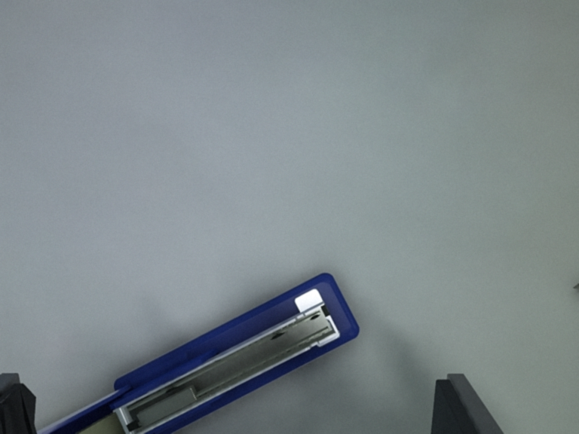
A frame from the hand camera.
Input: the depth at the blue stapler seen at [318, 305]? Report lengths in cm. A rough figure will do. Return JSON.
Output: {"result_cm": 22}
Input: I need the depth offset of pixel [507, 107] relative to pixel [188, 373], please. Report lengths in cm. A rough figure will do. Return JSON.
Output: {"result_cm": 4}
Input: how far away is pixel [430, 186] from the camera in this shot
Report lengths in cm. A rough figure will do. Return JSON.
Output: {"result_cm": 25}
Input: how far past pixel [277, 352] is pixel [78, 77], depth-wise
Report lengths in cm. A rough figure will do. Return JSON.
Output: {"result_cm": 4}
Input: What's the z-distance of pixel [111, 59] from the camera? Report lengths in cm. A rough figure will do. Return JSON.
Output: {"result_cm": 26}
Input: Checking: how far is pixel [353, 92] from my camera right now? Report lengths in cm. A rough figure will do. Return JSON.
Output: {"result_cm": 26}
Input: For the log: distance between pixel [188, 373] and the blue stapler seen at [318, 305]? Report lengths in cm. A rough figure will do. Return JSON.
Output: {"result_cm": 7}
